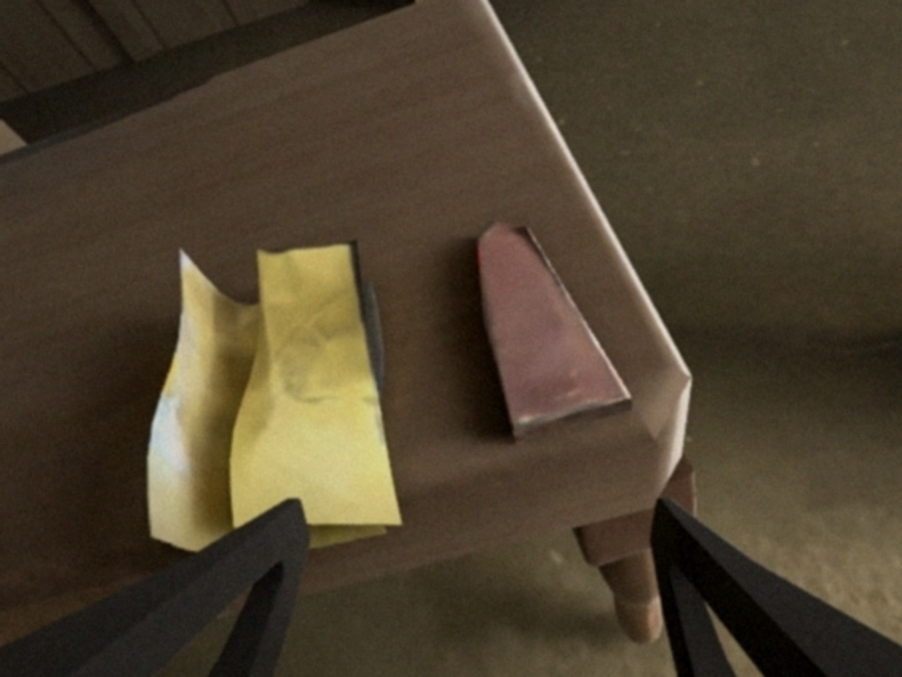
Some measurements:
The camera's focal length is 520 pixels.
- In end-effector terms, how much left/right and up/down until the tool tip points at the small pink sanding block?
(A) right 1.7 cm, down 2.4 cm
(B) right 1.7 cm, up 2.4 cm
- B
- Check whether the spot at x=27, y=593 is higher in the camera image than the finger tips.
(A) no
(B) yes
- A
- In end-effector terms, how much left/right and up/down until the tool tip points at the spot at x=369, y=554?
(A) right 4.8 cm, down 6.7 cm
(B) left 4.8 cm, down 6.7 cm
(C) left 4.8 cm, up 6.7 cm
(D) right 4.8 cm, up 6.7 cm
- B
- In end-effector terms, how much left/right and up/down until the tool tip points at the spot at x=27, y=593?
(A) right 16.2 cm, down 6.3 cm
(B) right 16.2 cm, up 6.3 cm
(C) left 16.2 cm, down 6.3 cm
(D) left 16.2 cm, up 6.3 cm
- C
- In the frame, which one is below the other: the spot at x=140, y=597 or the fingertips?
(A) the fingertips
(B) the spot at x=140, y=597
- B
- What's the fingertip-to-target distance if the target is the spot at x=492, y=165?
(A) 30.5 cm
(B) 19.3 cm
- B
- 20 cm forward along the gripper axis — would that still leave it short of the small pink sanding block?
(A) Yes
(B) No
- B
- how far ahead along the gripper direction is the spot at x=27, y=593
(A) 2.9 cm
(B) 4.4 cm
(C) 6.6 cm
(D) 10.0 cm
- A
